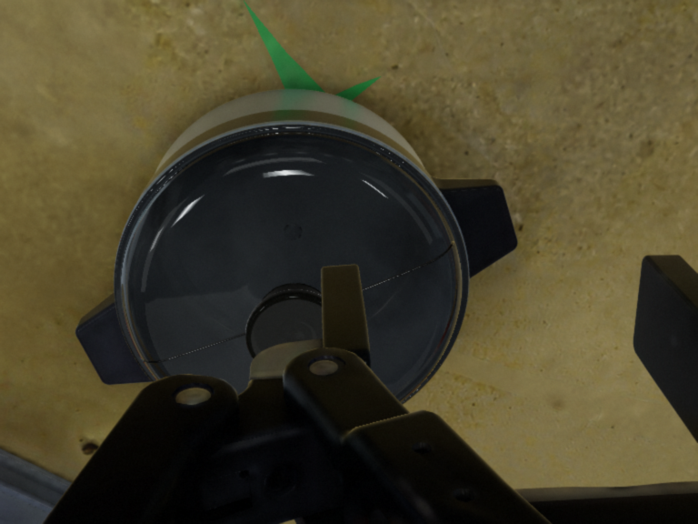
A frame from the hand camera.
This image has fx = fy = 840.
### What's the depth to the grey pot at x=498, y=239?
Roughly 29.5 cm.

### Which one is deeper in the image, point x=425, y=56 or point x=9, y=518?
Point x=9, y=518.

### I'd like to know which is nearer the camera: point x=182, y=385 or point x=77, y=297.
Point x=182, y=385.

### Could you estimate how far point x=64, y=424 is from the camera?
Roughly 38.4 cm.

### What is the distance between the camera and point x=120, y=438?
Roughly 10.5 cm.

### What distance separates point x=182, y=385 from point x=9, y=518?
Roughly 30.5 cm.

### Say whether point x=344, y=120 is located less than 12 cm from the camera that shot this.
No.

